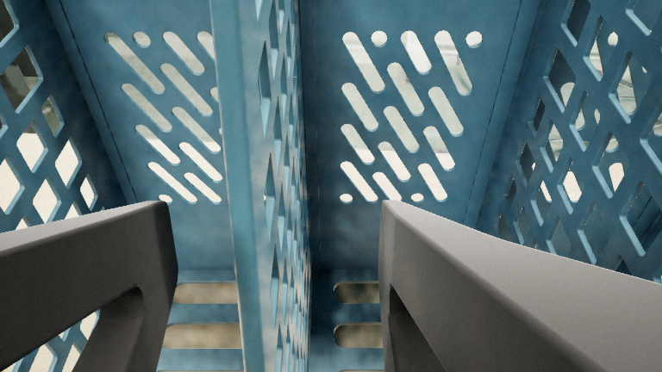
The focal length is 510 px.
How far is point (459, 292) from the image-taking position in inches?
1.43

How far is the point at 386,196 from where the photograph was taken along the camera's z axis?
0.754 feet

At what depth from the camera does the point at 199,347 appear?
0.240 meters

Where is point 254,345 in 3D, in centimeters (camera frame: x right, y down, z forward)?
(-1.2, 2.5, 7.8)

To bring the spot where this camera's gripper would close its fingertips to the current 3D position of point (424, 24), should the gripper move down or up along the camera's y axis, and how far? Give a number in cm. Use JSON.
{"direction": "up", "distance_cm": 6.3}

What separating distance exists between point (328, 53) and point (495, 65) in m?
0.060

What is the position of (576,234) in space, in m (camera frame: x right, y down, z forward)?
(0.069, 0.014, 0.143)

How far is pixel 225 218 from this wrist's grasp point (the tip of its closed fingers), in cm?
16.3

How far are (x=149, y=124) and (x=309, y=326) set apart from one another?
11.8cm

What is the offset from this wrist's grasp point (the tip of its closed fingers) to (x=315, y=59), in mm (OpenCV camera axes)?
(3, -53, 99)

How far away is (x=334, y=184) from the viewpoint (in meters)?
0.224

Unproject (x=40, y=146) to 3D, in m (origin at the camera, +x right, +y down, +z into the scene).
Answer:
(-0.197, -0.027, 0.345)

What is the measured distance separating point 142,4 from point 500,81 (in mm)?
128

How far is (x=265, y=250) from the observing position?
0.086 m

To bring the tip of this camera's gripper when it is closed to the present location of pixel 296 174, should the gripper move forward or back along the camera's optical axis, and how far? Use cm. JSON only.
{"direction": "forward", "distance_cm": 7.5}

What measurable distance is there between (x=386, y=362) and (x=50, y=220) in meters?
0.143

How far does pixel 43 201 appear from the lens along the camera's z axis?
0.309 m

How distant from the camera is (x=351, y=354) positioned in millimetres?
234

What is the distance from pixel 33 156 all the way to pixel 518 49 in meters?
0.310

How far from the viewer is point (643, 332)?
2.3 centimetres

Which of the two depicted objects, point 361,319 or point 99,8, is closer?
point 99,8

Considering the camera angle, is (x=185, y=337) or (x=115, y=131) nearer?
(x=115, y=131)

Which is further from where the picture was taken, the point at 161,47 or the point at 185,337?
the point at 185,337

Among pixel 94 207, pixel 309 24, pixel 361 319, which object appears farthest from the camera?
pixel 361 319

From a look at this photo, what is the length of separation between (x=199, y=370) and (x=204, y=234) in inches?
2.46

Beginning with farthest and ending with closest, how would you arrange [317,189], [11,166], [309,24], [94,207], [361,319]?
[361,319] > [317,189] > [94,207] > [309,24] > [11,166]

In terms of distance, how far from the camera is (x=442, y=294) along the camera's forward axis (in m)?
0.041
